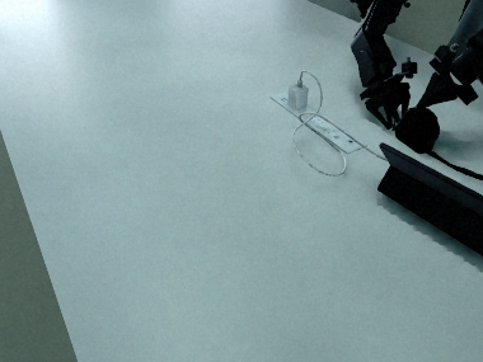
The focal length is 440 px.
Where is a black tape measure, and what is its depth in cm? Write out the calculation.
Location: (421, 130)
Edge pixels: (403, 113), (434, 144)
Size in pixels = sqrt((434 - 403)^2 + (144 - 113)^2) = 44 px
Physical size ≈ 9.3 cm
Depth = focal length * physical size / size in pixels = 440 * 9.3 / 44 = 93.0 cm
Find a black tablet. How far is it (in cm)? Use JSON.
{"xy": [427, 187], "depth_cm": 76.1}
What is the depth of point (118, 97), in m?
1.067
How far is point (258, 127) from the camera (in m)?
0.985
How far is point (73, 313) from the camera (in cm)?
57.7
